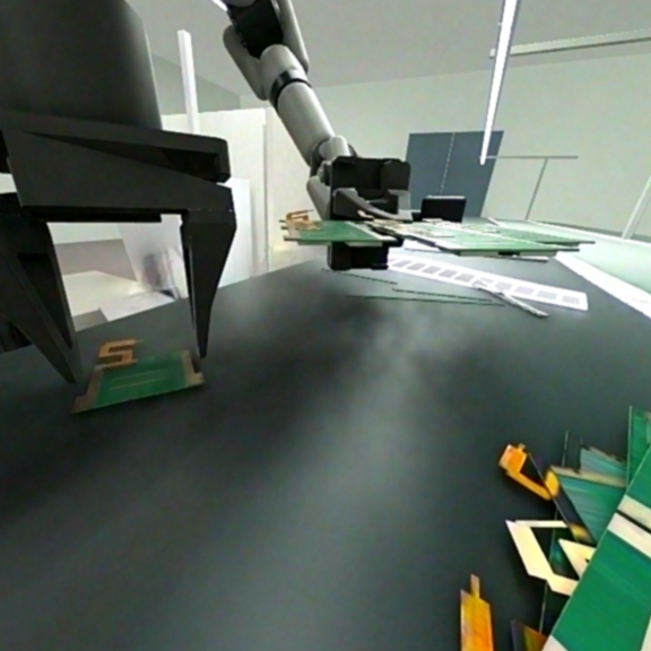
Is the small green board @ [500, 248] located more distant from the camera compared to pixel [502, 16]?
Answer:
no
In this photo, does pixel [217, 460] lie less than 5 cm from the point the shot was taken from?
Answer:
no
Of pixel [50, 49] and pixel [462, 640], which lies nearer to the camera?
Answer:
pixel [462, 640]
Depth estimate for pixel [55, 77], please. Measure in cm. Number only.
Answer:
9.4
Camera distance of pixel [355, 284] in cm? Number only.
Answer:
35.0
